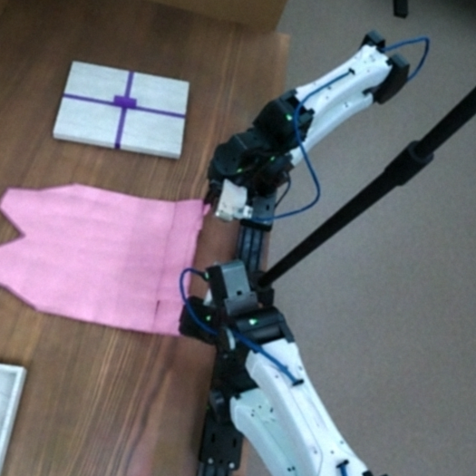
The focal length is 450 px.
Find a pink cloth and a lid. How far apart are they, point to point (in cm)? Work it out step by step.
Pink cloth: pixel (53, 265), depth: about 93.6 cm
Lid: pixel (112, 96), depth: about 112.7 cm
Gap across the image: about 42.3 cm
Depth gap = 112.7 - 93.6 = 19.1 cm
Distance = sqrt(gap across the image^2 + depth gap^2) = sqrt(42.3^2 + 19.1^2) = 46.4 cm
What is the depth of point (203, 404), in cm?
86.7
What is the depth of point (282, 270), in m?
0.838
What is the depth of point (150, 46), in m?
1.245
